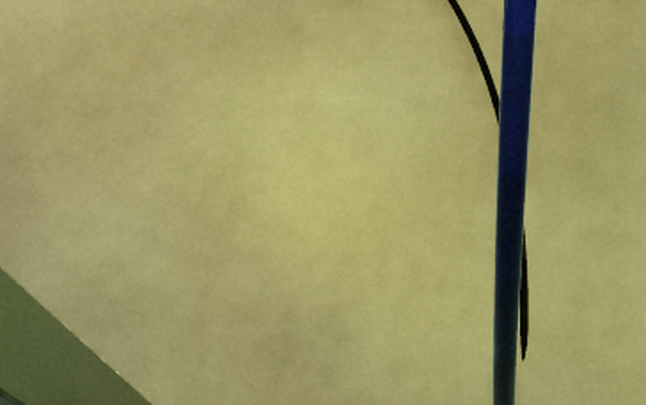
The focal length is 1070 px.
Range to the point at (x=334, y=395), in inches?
Somewhere near 34.1 inches.
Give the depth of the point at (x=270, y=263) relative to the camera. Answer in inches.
Looks like 36.4 inches.
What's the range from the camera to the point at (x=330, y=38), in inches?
The point at (x=330, y=38) sits about 40.0 inches away.
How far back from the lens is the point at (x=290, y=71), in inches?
About 39.6 inches.
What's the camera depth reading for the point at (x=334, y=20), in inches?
40.3 inches or so.
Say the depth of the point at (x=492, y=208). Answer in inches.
36.1 inches, roughly.
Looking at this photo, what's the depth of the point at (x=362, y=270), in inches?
Roughly 35.8 inches.
